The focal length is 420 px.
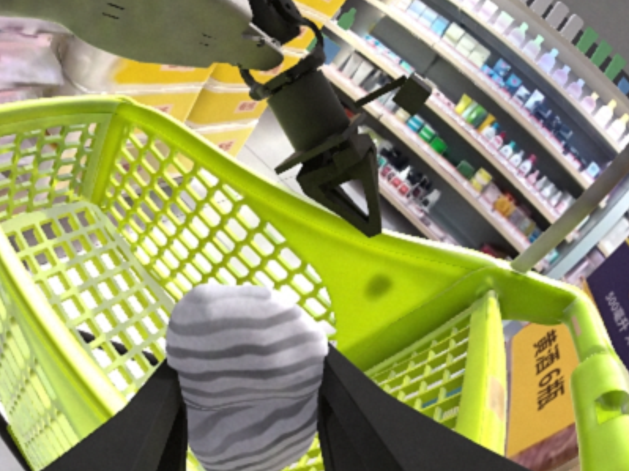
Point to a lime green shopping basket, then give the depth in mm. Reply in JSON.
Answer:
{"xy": [54, 396], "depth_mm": 186}

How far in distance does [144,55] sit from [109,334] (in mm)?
300

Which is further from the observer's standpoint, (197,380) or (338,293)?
(338,293)

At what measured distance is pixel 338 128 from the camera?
0.34 meters

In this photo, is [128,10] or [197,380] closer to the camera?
[197,380]

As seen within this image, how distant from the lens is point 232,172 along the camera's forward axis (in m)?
0.40

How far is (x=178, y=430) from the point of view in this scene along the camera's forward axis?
0.09 meters

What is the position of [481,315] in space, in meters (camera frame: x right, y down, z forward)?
(0.148, 0.073, 0.345)

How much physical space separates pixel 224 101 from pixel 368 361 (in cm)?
75.3

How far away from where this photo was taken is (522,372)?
63.4cm

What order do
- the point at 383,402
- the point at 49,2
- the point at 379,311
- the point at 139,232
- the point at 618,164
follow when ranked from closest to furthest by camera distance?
the point at 383,402, the point at 49,2, the point at 618,164, the point at 379,311, the point at 139,232

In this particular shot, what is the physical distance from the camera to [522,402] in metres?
0.56

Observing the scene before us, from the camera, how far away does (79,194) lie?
454 millimetres

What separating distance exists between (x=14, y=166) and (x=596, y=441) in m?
0.53

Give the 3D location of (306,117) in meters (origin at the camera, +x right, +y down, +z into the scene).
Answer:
(-0.006, -0.096, 0.330)

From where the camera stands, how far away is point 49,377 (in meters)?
0.18

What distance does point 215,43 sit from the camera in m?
0.28

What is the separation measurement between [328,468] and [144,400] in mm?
48
